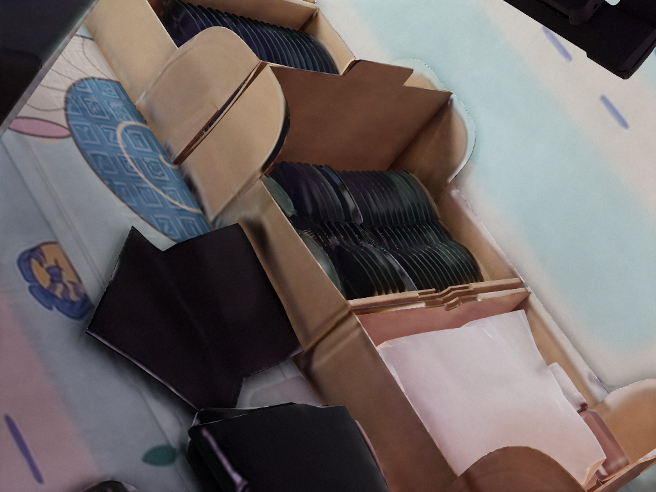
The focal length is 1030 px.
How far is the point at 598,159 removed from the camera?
31.94 inches

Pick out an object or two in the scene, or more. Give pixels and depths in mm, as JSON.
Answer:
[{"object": "black flat squares", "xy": [156, 321], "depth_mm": 586}]

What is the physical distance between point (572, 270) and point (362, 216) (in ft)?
0.594

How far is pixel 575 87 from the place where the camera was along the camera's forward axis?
0.816 m

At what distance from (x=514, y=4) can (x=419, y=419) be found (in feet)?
0.913

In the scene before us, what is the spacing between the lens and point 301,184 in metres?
0.757

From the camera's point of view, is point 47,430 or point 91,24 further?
point 91,24

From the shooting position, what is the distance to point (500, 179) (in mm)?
870

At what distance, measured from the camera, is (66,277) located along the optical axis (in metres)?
0.575

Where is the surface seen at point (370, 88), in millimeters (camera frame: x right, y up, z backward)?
(33, 121, -785)

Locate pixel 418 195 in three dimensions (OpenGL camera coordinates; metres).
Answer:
(0.077, 0.044, -0.882)

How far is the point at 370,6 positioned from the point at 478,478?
0.488m

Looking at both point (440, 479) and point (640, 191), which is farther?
point (640, 191)

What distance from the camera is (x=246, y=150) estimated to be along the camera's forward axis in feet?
2.243

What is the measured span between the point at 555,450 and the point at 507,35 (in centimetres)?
34.2

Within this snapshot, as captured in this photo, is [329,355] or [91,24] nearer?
[329,355]

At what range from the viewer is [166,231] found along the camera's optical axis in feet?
2.166

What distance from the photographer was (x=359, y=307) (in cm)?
65.6
